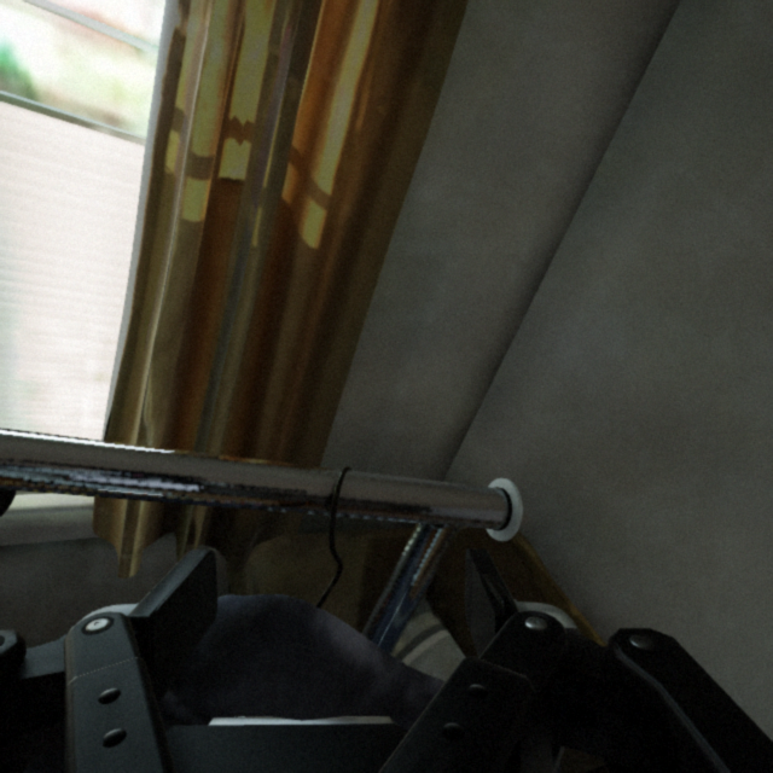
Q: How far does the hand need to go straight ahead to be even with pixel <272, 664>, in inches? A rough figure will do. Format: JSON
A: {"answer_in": 3}
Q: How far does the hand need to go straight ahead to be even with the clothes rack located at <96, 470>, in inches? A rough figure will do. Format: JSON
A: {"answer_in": 2}
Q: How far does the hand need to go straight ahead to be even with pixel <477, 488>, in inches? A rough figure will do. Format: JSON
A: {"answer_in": 5}
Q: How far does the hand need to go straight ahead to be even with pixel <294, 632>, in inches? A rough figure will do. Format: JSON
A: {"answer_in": 3}
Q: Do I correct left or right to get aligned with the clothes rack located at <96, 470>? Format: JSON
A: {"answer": "left"}
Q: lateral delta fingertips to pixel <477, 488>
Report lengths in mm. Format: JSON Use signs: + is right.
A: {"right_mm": 68}
